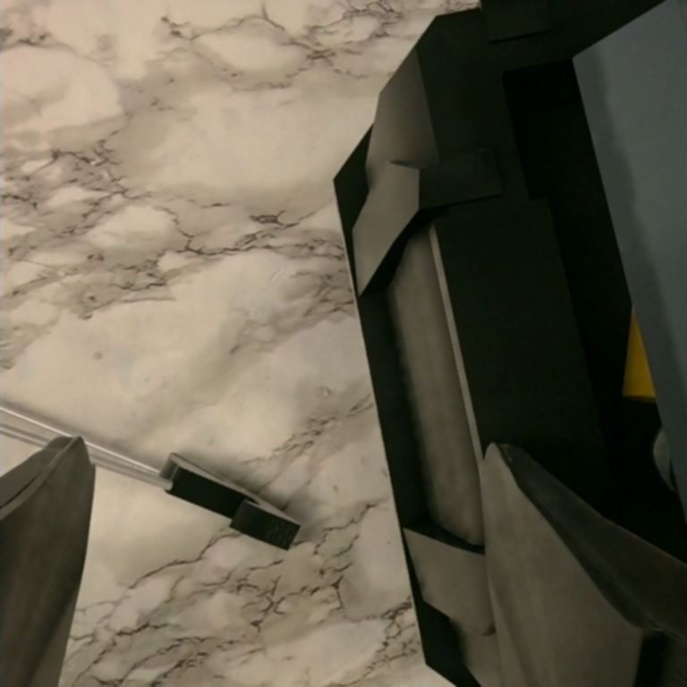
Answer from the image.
pixel column 349, row 326 distance to camera: 15 inches
pixel column 656, row 406 → the wire stand @ column 213, row 495 length: 8 inches
pixel column 656, row 406 depth: 7 inches
relative depth the wire stand @ column 213, row 495 wrt pixel column 461, row 385: 7 inches
depth excess of pixel column 85, row 216 over pixel column 450, row 394: 8 inches
pixel column 600, row 433 depth estimate: 6 inches
